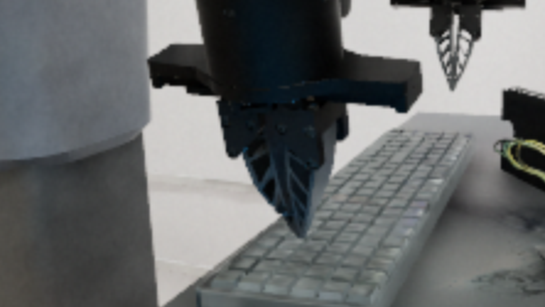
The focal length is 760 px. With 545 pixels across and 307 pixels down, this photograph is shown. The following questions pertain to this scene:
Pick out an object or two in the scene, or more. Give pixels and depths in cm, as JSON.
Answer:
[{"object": "dark grey keyboard", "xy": [376, 202], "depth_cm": 59.2}]

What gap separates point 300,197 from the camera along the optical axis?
39.9cm

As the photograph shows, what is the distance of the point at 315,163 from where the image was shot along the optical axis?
1.212ft

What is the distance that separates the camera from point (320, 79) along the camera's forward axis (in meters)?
0.345

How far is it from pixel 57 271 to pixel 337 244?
0.186m

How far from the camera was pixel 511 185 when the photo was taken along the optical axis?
69.3 cm

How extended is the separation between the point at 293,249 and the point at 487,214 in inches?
7.75

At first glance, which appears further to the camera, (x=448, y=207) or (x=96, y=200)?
(x=448, y=207)

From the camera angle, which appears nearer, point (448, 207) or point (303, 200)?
point (303, 200)

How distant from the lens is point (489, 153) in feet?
2.641

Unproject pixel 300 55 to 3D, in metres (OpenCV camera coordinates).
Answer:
(0.013, -0.043, 0.338)

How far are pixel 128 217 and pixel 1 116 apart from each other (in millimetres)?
136

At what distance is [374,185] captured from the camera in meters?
0.635

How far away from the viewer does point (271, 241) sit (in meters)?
0.522

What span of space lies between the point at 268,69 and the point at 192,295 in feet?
0.694

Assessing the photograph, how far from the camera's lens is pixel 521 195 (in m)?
0.664

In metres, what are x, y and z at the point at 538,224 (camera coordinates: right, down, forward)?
(0.212, 0.057, 0.591)
